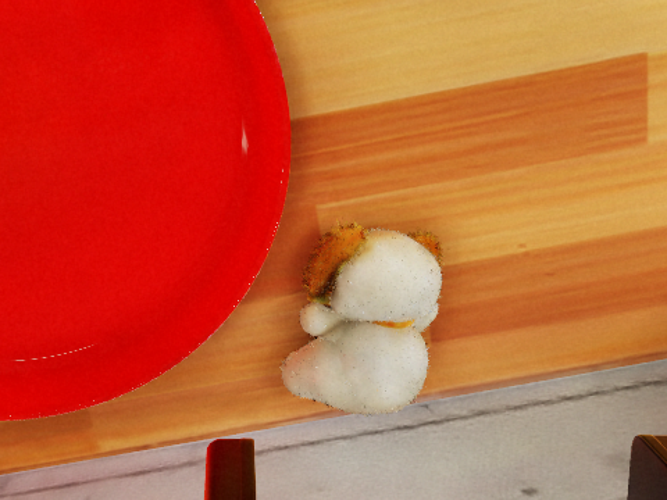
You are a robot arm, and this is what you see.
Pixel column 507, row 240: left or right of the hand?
Right, no doubt.
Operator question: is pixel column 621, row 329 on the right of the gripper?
Yes
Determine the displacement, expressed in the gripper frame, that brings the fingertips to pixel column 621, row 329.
The gripper should go 0.098 metres right, 0.029 metres down and 0.177 metres forward.
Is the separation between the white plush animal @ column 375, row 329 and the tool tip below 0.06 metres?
No
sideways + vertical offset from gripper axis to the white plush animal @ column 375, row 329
It's 0.009 metres right and 0.018 metres down.
